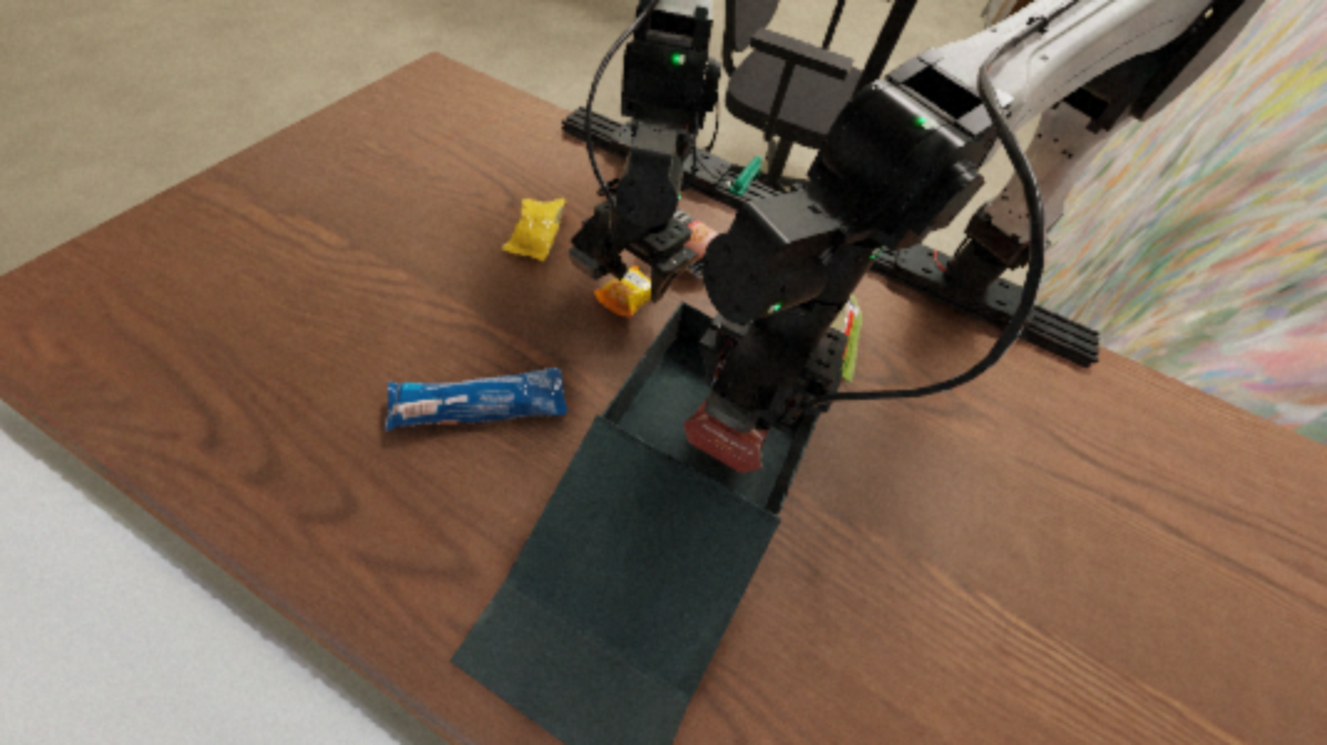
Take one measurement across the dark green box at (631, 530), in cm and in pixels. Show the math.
True size: about 20.1 cm
Opposite edges: (557, 486), (742, 597)
Size in the image = sqrt((742 - 557)^2 + (597 - 486)^2) = 216 px
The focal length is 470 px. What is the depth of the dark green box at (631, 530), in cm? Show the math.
Depth = focal length * true size / size in the image = 470 * 20.1 / 216 = 43.7 cm
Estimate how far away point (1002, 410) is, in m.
0.615
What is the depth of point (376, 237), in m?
0.656
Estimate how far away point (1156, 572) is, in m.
0.522
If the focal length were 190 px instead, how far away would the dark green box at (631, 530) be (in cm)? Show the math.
Depth = focal length * true size / size in the image = 190 * 20.1 / 216 = 17.7 cm
